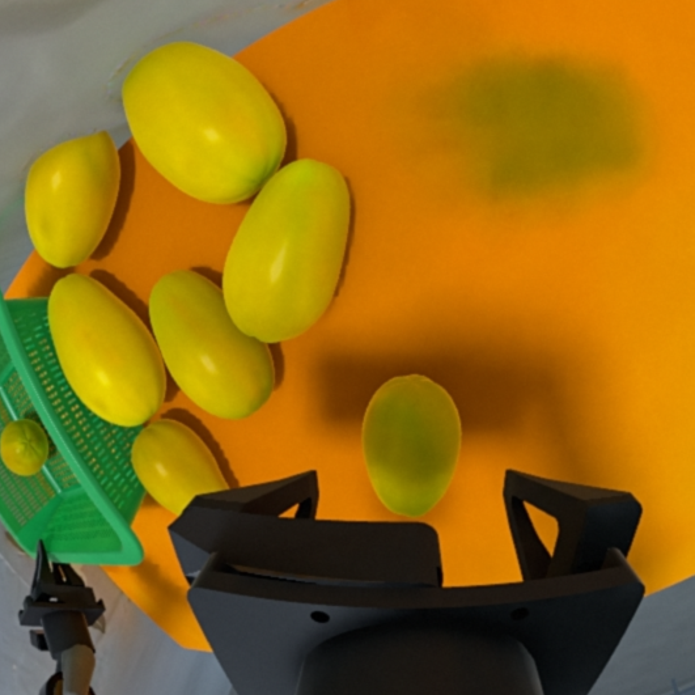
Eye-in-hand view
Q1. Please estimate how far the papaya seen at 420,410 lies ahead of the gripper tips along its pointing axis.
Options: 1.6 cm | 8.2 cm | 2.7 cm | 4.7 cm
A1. 4.7 cm

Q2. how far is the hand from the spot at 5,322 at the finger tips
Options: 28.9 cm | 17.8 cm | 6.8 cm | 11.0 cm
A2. 28.9 cm

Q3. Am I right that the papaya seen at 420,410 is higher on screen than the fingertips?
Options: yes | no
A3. yes

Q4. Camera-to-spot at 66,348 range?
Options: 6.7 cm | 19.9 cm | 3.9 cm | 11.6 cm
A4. 19.9 cm

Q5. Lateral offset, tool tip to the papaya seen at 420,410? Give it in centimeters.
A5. Right by 0.6 cm

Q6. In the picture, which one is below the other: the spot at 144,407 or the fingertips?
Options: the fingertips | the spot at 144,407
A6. the fingertips

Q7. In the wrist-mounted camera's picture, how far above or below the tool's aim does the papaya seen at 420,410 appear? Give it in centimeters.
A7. Up by 1.9 cm

